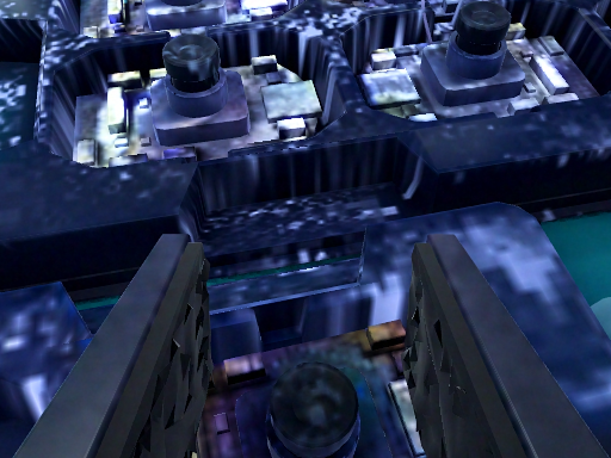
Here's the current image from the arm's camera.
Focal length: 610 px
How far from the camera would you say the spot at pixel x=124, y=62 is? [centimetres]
17.6 cm.
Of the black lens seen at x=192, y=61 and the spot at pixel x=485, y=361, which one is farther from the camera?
The black lens seen at x=192, y=61.
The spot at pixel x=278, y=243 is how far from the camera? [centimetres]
14.9 cm.
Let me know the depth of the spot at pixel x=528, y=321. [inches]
4.7 in.
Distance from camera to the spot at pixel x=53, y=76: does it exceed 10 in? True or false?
False.
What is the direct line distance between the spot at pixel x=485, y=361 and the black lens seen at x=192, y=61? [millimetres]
113 mm.
